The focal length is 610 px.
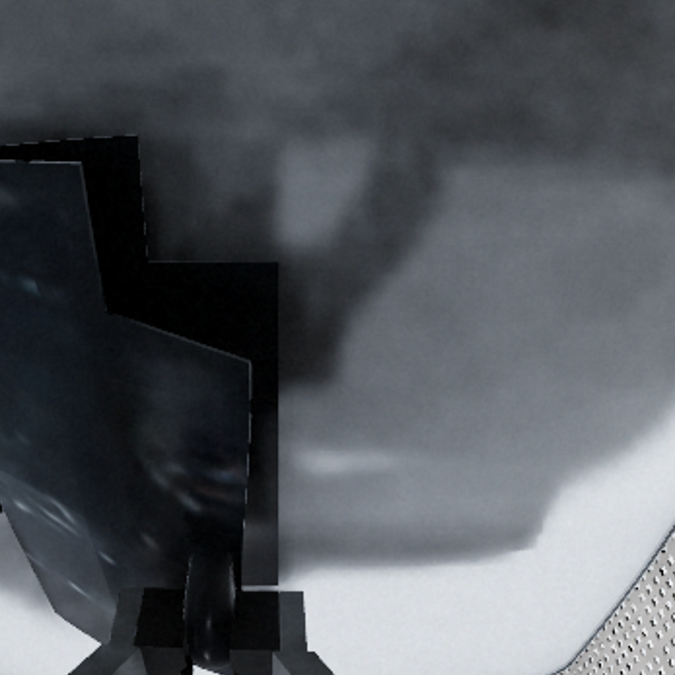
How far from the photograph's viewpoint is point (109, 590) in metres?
0.13

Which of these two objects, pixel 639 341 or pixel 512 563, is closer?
pixel 639 341

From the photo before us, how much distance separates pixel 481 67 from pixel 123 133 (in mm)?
62

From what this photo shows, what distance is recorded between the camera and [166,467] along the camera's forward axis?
4.09 inches

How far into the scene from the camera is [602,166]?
0.349 ft

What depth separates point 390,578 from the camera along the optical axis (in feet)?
0.58

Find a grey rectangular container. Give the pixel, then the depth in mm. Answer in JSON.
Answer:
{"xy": [568, 251], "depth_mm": 116}

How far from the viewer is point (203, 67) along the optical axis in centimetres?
9.0

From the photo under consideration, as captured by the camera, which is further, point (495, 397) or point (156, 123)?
point (495, 397)

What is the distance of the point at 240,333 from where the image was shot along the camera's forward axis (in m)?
0.12

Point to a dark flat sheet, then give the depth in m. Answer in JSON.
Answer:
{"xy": [65, 331], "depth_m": 0.097}

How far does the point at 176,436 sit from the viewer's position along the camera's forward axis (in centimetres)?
10.1

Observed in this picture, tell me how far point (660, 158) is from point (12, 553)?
0.655 ft

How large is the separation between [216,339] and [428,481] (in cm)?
6.8

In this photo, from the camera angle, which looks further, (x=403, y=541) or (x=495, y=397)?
(x=403, y=541)

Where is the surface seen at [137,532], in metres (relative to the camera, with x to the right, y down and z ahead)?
(-0.040, 0.040, 0.114)

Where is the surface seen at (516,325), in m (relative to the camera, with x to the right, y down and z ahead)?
(0.038, -0.003, 0.126)

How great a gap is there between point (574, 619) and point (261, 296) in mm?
188

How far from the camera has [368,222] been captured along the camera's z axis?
0.11 metres
